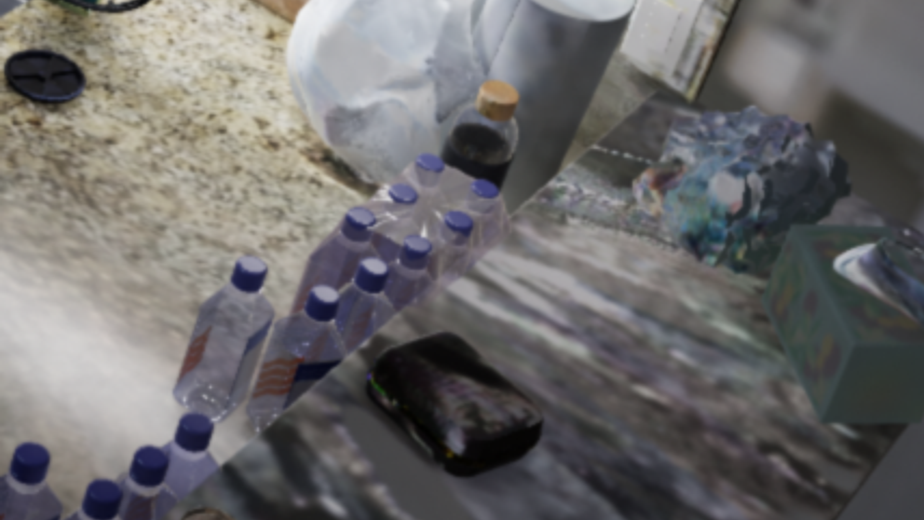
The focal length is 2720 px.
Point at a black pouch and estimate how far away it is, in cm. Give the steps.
Position in the image: (437, 367)
Edges: (392, 345), (515, 461)
Size in pixels = √((515 - 392)² + (461 - 345)²) = 169 px
Physical size ≈ 15.7 cm
Distance from the camera = focal length × physical size / size in pixels = 2720 × 15.7 / 169 = 252.7 cm
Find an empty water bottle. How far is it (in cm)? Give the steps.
Position in the image: (249, 311)
Edges: (194, 325), (263, 348)
Size in pixels = √((263 - 194)² + (348 - 325)²) = 73 px
Physical size ≈ 7.3 cm
Distance from the camera = focal length × physical size / size in pixels = 2720 × 7.3 / 73 = 272.0 cm
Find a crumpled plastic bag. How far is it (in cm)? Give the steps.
Position in the image: (745, 175)
Edges: (677, 241), (798, 121)
Size in pixels = √((798 - 677)² + (241 - 121)²) = 170 px
Physical size ≈ 18.1 cm
Distance from the camera = focal length × physical size / size in pixels = 2720 × 18.1 / 170 = 289.6 cm
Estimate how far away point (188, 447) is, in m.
2.38
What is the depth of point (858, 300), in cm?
275.0
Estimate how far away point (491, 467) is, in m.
2.51
